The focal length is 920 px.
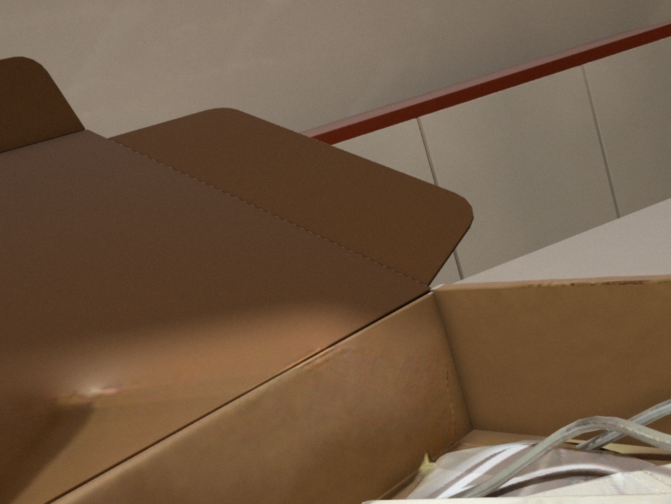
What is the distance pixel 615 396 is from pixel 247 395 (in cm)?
13.8

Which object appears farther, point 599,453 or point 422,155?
point 422,155

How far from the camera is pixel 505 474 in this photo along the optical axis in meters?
0.325

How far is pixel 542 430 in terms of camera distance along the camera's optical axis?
14.86 inches

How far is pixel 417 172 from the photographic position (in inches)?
81.83

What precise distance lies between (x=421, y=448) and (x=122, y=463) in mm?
136

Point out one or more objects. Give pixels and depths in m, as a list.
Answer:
- cable [579, 426]: 0.308 m

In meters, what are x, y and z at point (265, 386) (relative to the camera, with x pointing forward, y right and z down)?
(0.333, -0.025, 0.049)

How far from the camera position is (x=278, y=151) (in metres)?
0.507

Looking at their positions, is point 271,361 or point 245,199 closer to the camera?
point 271,361

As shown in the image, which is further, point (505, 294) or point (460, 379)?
point (460, 379)

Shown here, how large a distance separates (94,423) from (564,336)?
17.6 cm

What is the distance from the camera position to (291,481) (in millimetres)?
338

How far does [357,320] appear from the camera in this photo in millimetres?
373

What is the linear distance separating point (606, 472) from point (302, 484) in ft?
0.358

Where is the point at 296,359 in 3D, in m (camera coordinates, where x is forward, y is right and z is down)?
(0.348, -0.015, 0.041)

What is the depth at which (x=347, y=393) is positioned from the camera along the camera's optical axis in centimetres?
35.8

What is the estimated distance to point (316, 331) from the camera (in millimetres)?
366
